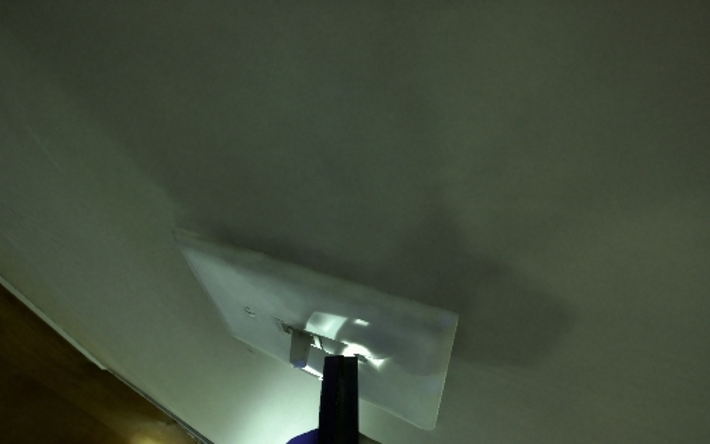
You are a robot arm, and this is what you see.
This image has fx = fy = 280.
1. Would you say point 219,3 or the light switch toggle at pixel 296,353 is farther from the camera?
The light switch toggle at pixel 296,353 sits farther back.
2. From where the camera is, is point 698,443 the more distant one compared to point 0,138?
No.
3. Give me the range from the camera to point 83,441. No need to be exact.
Maybe 1.26m.
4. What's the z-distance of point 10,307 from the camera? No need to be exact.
Around 0.97m.
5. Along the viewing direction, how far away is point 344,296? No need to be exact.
I'd say 0.09m.
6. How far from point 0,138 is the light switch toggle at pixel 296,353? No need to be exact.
roughly 0.22m
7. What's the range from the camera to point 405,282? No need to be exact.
Maybe 0.08m.
